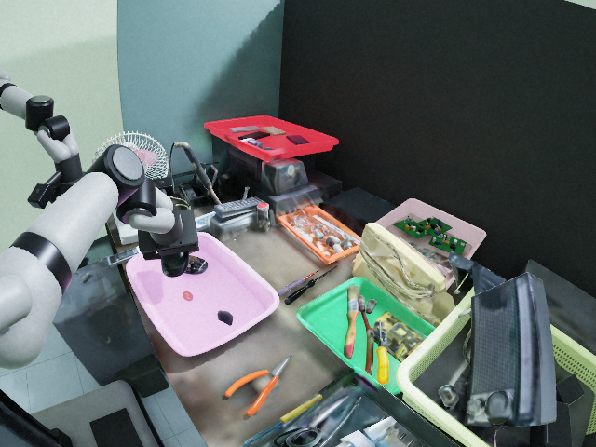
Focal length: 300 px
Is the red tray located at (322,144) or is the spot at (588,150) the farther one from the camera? The red tray located at (322,144).
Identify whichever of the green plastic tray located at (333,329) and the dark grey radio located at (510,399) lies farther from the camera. The green plastic tray.
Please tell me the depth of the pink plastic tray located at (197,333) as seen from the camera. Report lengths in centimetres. Approx. 47.4 cm.
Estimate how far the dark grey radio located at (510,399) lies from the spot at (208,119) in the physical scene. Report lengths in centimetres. Approx. 110.1 cm.
